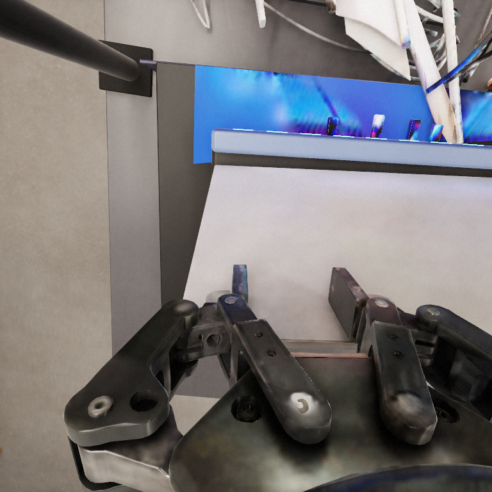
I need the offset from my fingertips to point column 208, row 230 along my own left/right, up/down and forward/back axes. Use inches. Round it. 2 inches to the left, 0 inches up and 3 inches forward
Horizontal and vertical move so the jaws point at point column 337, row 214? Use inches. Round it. 2 inches to the right and 0 inches up
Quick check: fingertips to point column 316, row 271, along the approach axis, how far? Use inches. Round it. About 1 inch
